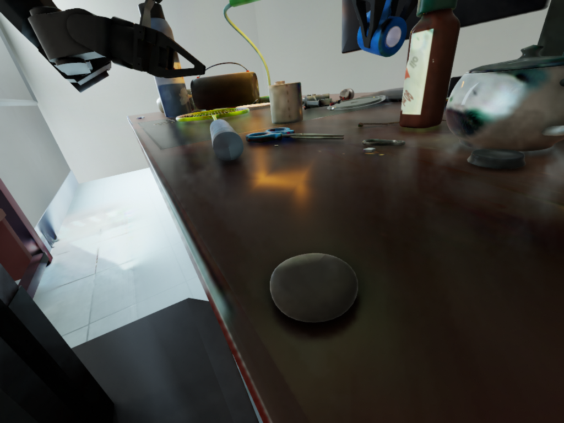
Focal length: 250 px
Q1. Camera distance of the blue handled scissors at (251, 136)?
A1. roughly 31.3 centimeters

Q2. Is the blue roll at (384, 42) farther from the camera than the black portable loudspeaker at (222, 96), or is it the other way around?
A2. the black portable loudspeaker

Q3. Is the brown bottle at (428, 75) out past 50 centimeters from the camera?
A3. no

